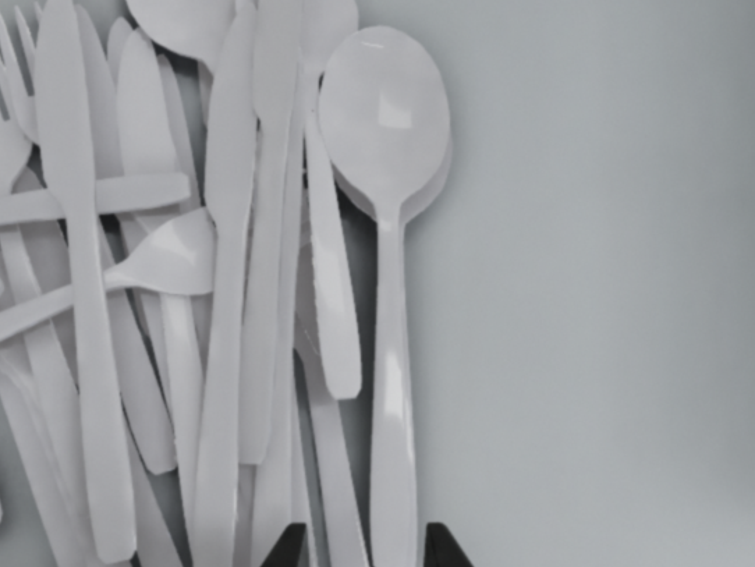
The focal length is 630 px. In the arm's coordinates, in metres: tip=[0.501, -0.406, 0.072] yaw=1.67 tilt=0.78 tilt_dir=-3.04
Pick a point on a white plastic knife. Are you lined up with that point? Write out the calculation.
White plastic knife: at (276, 101)
Spot straight below the gripper: (367, 534)
Offset right in the image ≈ -0.024 m
Offset up in the image ≈ 0.115 m
Image right, in the arm's axes = (cos(yaw), sin(yaw)) = (cos(1.67), sin(1.67)) = (-0.099, 0.995)
Image up, in the arm's axes = (-sin(yaw), cos(yaw)) = (-0.995, -0.099)
Move = offset right × image right + offset up × image up = -0.024 × (-0.099, 0.995) + 0.115 × (-0.995, -0.099) = (-0.112, -0.035) m
New position = tip + move = (0.501, -0.406) + (-0.112, -0.035) = (0.389, -0.441) m
Distance to move = √((-0.112)² + (-0.035)²) = 0.117 m
Lined up (within 0.02 m)? 0.117 ≥ 0.02, so no
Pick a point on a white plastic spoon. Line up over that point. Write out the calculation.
White plastic spoon: at (371, 102)
Spot straight below the gripper: (367, 534)
Offset right in the image ≈ 0.002 m
Offset up in the image ≈ 0.119 m
Image right, in the arm's axes = (cos(yaw), sin(yaw)) = (cos(1.67), sin(1.67)) = (-0.099, 0.995)
Image up, in the arm's axes = (-sin(yaw), cos(yaw)) = (-0.995, -0.099)
Move = offset right × image right + offset up × image up = 0.002 × (-0.099, 0.995) + 0.119 × (-0.995, -0.099) = (-0.119, -0.010) m
New position = tip + move = (0.501, -0.406) + (-0.119, -0.010) = (0.382, -0.416) m
Distance to move = √((-0.119)² + (-0.010)²) = 0.119 m
Lined up to begin with (within 0.02 m)? 0.119 ≥ 0.02, so no
